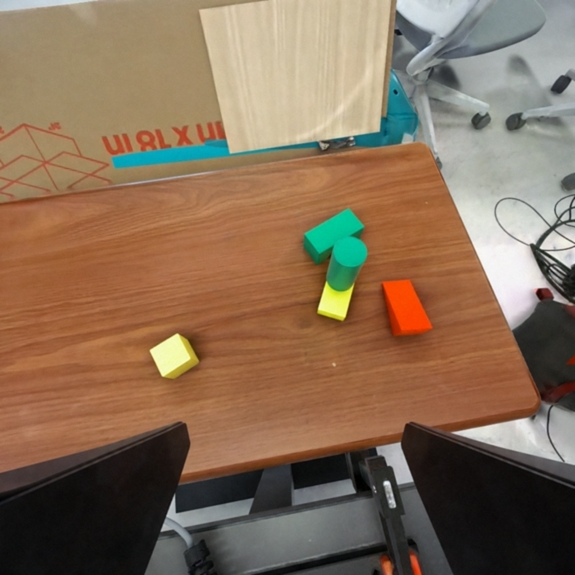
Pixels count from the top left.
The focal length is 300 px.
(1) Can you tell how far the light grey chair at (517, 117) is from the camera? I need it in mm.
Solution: 1329mm
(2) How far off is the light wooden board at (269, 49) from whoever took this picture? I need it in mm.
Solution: 359mm
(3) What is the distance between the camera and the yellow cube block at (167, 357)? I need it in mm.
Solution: 278mm
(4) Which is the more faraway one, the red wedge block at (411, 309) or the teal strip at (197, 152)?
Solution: the teal strip
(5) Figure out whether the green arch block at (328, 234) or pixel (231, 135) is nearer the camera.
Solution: the green arch block at (328, 234)
